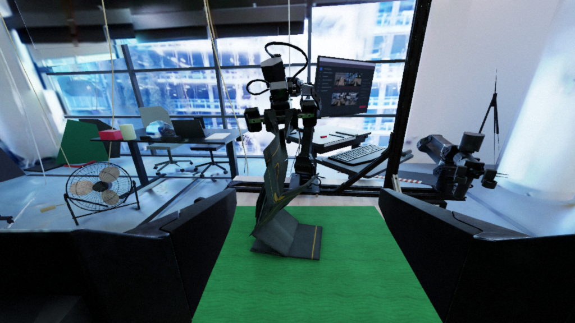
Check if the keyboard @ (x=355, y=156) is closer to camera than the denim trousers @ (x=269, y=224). no
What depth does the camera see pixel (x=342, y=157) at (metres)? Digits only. 1.123
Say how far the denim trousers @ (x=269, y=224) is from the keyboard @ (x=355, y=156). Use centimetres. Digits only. 82.7
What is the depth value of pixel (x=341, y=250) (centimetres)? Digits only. 44.4
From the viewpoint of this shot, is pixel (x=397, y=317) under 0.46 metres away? yes
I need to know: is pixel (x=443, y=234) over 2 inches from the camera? yes
